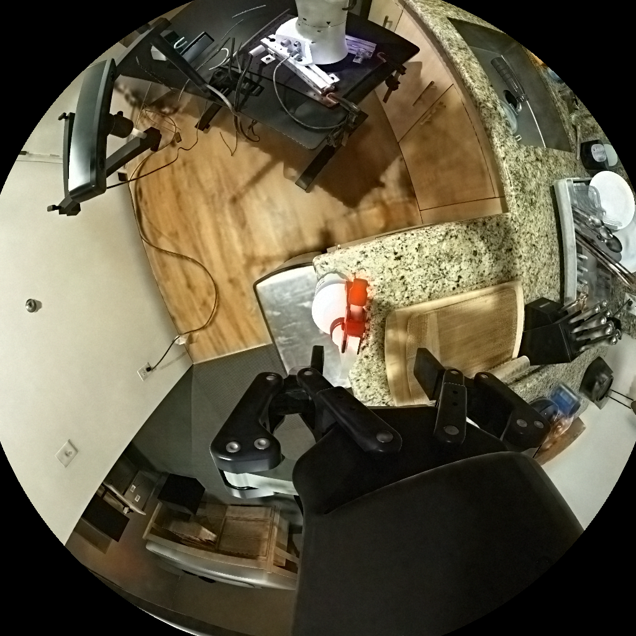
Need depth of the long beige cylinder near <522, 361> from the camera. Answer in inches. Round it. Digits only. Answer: 20
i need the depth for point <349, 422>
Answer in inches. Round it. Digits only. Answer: 3
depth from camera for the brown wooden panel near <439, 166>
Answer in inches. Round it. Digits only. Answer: 29
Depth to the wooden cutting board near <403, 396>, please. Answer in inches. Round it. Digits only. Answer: 23
